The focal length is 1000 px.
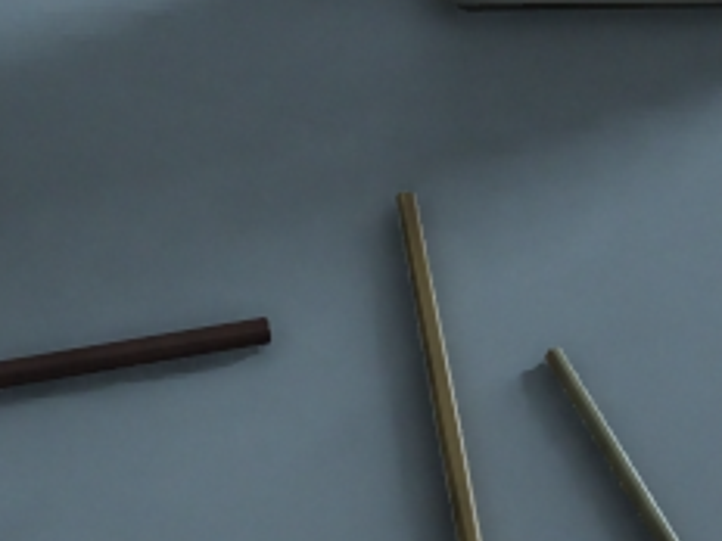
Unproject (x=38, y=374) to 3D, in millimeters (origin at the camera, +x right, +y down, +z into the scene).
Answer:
(-91, 30, 276)

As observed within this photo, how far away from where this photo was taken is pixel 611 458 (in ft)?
0.869

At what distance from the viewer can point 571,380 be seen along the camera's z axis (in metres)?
0.281

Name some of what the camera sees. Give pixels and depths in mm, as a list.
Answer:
- golden tan chopstick [406,222]: 319 mm

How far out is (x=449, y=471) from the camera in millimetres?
259

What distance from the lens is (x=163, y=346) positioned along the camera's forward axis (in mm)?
282

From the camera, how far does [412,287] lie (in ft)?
0.996

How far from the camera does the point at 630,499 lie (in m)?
0.259

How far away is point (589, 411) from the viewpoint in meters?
0.274

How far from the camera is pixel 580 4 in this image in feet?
1.341

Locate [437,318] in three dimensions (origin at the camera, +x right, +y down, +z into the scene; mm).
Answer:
(22, 15, 293)
